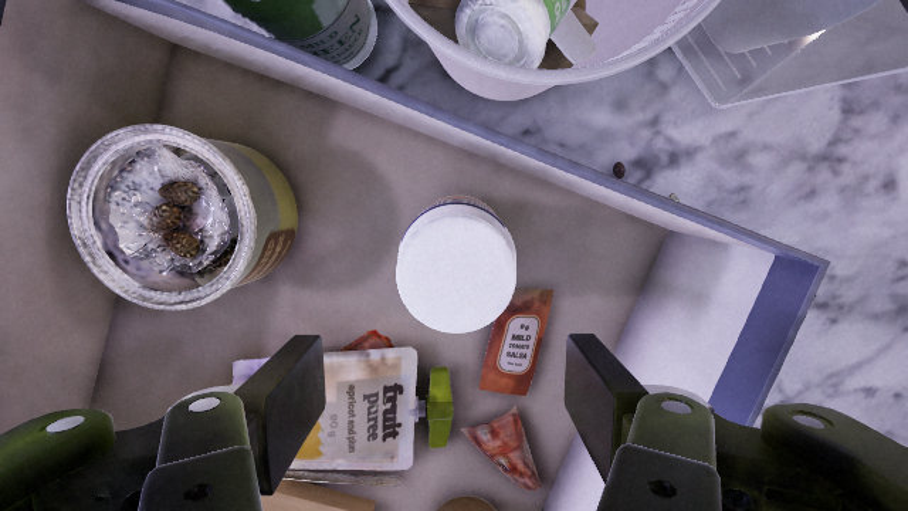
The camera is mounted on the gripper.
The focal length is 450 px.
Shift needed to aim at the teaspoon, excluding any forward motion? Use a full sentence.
In the wrist camera view, aligning the jaws with the teaspoon takes a move of 5.0 cm to the left and 14.1 cm down.
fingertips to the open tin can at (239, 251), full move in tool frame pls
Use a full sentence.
In the gripper's own frame, the offset from the fingertips to the open tin can at (239, 251) is 9.9 cm to the left, 1.7 cm up and 8.6 cm forward.
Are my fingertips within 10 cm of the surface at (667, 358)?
No.
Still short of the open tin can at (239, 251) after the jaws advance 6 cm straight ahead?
Yes.
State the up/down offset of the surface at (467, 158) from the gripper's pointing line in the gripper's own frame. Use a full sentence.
Seen from the wrist camera, the surface at (467, 158) sits off the gripper axis vertically, at 6.3 cm up.
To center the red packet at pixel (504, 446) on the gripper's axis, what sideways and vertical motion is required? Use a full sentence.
To center the red packet at pixel (504, 446) on the tool axis, the gripper moves 3.3 cm to the right and 11.1 cm down.
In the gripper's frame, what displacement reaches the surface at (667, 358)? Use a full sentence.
Measured from the fingertips in the tool frame, the surface at (667, 358) lies 10.7 cm to the right, 3.5 cm down and 8.5 cm forward.
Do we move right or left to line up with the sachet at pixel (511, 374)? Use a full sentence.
In the photo, the sachet at pixel (511, 374) is found to the right of the gripper.
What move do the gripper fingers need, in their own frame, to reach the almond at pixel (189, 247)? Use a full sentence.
The hand-frame displacement from the fingertips to the almond at pixel (189, 247) is 13.1 cm to the left, 1.7 cm up and 10.1 cm forward.
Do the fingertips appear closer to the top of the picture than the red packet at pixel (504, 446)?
Yes.
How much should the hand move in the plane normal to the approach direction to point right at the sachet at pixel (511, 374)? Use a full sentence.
In the tool frame, pointing the fingers straight at the sachet at pixel (511, 374) calls for a shift of 3.7 cm to the right and 6.5 cm down.
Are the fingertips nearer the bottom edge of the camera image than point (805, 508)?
No.
